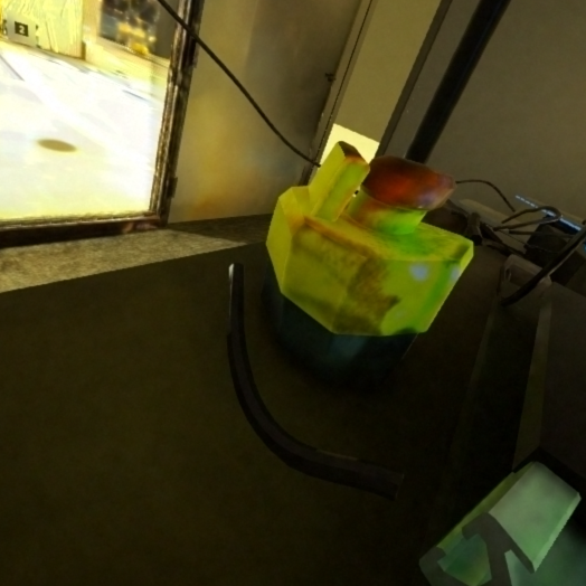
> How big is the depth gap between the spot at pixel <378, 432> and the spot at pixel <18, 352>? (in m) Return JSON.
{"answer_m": 0.023}
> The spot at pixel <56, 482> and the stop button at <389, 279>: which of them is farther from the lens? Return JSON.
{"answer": "stop button at <389, 279>"}
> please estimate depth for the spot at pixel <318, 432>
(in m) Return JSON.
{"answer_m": 0.125}
